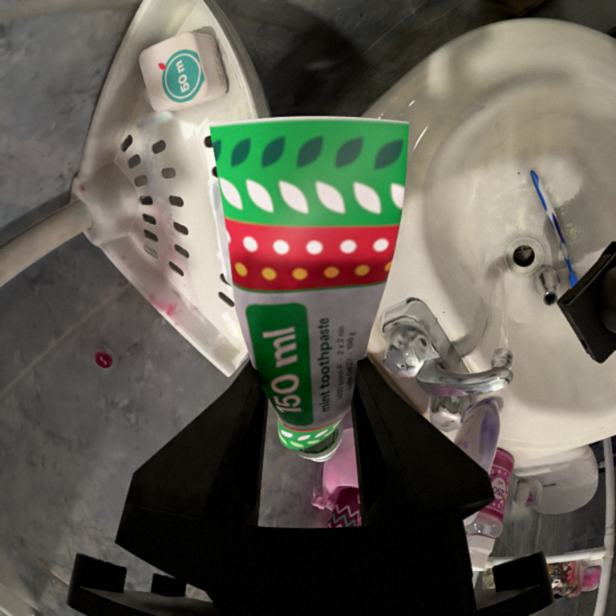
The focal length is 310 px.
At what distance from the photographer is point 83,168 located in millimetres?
164

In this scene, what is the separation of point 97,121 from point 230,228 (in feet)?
0.526

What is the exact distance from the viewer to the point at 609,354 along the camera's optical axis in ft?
0.565

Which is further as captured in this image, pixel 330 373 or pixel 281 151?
pixel 330 373

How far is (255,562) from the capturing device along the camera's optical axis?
4.2 cm

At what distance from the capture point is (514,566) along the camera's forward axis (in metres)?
0.039

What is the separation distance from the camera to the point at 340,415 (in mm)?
123

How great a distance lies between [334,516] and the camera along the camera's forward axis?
23.0 centimetres

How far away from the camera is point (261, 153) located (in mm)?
62

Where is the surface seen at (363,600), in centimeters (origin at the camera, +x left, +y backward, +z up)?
(-1.0, -3.5, -5.0)

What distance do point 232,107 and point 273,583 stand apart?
0.609 feet

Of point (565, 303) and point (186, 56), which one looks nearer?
point (186, 56)

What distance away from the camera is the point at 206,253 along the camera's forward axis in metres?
0.202

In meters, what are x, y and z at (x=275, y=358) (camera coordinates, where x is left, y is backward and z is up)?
(0.011, -0.098, -0.016)

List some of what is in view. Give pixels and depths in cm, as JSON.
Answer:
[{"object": "white ceramic sink", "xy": [519, 260], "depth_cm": 37.3}, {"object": "chrome faucet", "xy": [448, 376], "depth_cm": 27.7}, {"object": "white rack", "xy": [609, 480], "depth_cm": 27.4}, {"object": "faucet handle", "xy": [400, 362], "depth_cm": 28.4}, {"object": "white dental floss pack", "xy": [175, 69], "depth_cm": 11.1}]

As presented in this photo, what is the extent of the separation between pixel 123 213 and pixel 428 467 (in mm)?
237

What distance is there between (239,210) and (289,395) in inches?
2.57
